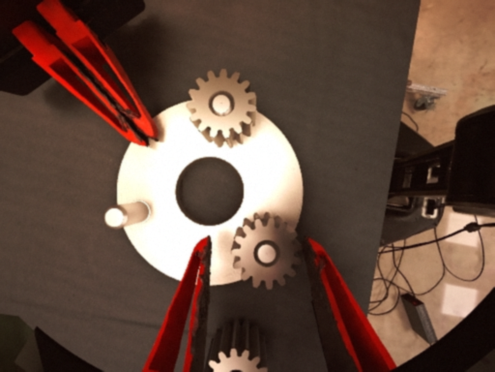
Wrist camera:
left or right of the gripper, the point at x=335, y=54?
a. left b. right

b

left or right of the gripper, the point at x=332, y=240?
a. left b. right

b

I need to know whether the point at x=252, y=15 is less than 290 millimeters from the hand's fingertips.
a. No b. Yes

b

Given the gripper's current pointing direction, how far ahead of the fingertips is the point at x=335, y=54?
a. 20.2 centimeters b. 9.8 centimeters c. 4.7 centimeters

b

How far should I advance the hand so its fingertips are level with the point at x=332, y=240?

1.6 centimeters

